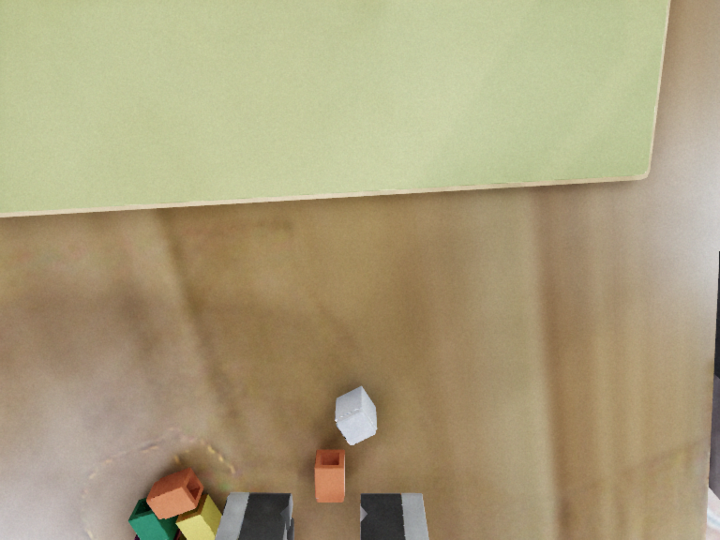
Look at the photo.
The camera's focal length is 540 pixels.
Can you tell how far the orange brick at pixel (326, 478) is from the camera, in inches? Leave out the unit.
6
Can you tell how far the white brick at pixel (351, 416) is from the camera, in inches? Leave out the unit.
5
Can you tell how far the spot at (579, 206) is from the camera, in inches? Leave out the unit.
5
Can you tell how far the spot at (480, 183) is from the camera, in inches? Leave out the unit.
5
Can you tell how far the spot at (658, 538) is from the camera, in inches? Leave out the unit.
6
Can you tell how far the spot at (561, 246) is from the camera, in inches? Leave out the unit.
5
